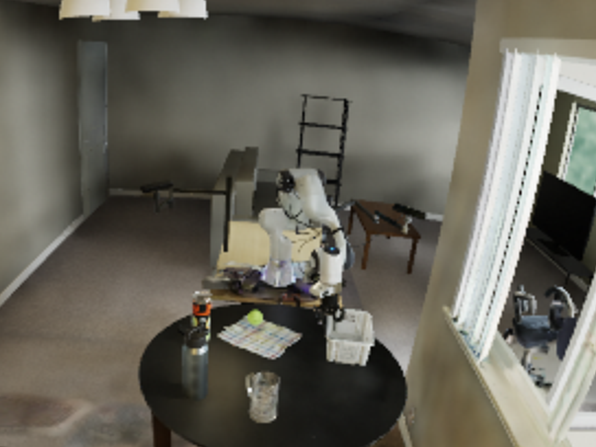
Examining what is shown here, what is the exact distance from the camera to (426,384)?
2.428 m

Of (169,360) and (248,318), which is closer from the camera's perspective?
(169,360)

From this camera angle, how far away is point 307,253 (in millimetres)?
3164

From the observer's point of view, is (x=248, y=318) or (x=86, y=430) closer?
(x=248, y=318)

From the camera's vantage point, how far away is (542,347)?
9.915ft

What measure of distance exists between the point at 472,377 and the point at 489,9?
157.8 centimetres

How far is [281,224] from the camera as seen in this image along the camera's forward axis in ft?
8.042

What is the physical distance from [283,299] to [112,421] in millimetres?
1174

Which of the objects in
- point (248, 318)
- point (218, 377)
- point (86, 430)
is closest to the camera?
point (218, 377)

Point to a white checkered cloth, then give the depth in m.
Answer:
(266,345), 2.040 m

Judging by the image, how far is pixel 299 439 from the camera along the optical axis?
152.0 centimetres

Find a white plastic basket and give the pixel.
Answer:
(358, 336)

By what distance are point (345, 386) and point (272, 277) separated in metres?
0.850

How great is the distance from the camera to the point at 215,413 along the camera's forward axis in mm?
1597

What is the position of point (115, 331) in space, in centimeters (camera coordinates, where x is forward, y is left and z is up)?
(337.7, 130.5, -74.6)

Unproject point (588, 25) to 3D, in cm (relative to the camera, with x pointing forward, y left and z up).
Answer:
(130.0, -86.8, 64.1)

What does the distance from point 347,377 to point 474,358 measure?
0.517m

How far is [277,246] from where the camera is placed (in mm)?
2494

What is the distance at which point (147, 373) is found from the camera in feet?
5.784
